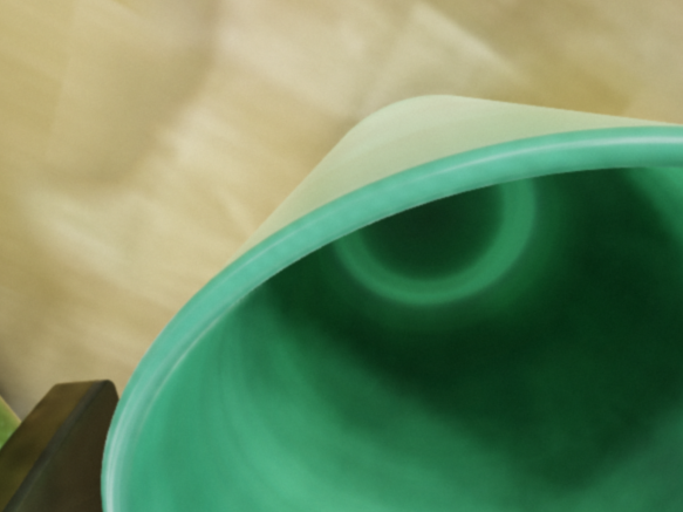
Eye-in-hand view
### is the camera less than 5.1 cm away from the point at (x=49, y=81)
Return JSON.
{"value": false}

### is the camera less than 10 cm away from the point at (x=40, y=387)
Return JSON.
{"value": false}

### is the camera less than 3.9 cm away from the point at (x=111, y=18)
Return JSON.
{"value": false}

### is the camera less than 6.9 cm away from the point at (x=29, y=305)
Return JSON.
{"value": false}

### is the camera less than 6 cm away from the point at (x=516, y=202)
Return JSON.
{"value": false}

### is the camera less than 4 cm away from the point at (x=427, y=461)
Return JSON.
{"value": false}

